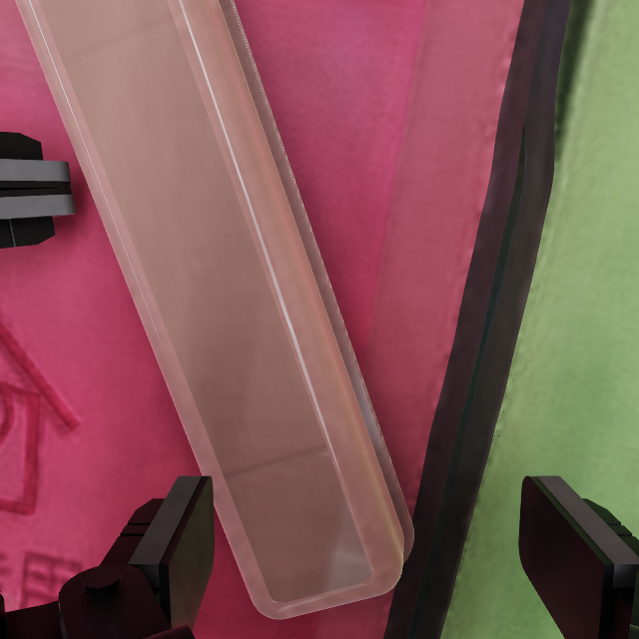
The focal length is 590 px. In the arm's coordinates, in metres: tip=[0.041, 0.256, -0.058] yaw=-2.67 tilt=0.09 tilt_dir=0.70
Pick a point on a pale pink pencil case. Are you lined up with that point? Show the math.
Pale pink pencil case: at (319, 497)
Spot straight below the gripper: (368, 481)
Gap right in the image ~ -0.012 m
Gap up in the image ~ -0.003 m
Image right, in the arm's axes = (cos(yaw), sin(yaw)) = (cos(-2.67), sin(-2.67)) = (-0.891, -0.454)
Image up, in the arm's axes = (-sin(yaw), cos(yaw)) = (0.454, -0.891)
Move = gap right * image right + gap up * image up = -0.012 * (-0.891, -0.454) + (-0.003) * (0.454, -0.891) = (0.009, 0.008) m
New position = tip + move = (0.041, 0.256) + (0.009, 0.008) = (0.050, 0.264) m
Distance to move = sqrt(0.009**2 + 0.008**2) = 0.012 m
Lined up (within 0.02 m)? 0.012 < 0.02, so yes
